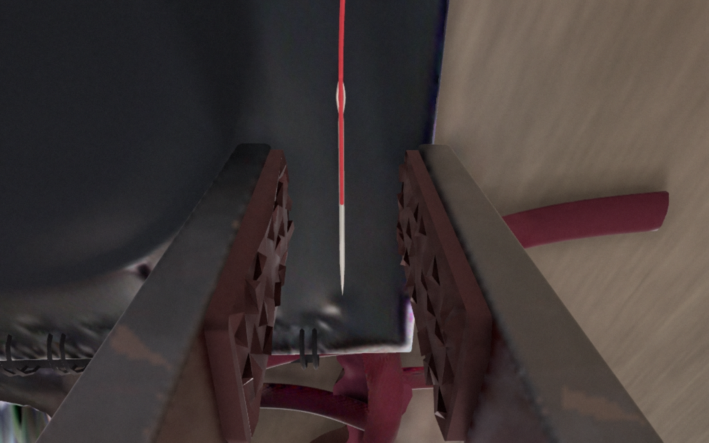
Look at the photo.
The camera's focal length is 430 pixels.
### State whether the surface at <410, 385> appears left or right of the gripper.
Right.

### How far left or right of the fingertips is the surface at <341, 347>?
0.1 cm to the left.

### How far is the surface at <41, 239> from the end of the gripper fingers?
About 5.9 cm.

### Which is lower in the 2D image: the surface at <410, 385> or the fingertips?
The surface at <410, 385>.

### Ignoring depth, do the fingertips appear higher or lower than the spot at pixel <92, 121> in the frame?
Lower.

